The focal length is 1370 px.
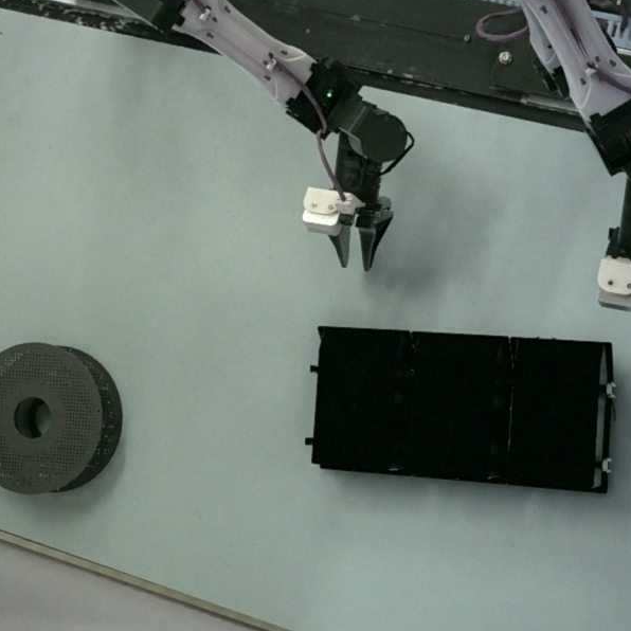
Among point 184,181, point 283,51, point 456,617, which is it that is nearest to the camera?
point 283,51

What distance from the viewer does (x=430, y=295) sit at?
1.75m

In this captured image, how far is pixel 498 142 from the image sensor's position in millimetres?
1745

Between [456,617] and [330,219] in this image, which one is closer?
[330,219]

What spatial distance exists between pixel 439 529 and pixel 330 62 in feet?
1.95

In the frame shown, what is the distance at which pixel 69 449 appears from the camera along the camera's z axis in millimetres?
1798

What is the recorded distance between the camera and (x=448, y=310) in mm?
1744

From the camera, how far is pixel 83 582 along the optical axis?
70.86 inches

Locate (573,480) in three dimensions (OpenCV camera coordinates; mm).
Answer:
(301, 192, 1604)

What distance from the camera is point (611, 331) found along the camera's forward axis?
1685mm

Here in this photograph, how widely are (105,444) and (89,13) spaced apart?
60.8cm

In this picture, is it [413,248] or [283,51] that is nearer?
[283,51]

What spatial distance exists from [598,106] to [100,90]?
0.78m

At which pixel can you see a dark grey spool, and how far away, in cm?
(79, 429), 179.6 cm

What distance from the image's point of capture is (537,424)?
162.2 centimetres

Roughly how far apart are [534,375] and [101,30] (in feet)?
2.57

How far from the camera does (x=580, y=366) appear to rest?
161.3 centimetres

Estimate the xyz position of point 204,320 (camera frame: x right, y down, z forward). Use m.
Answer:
(-0.148, 0.006, 1.833)
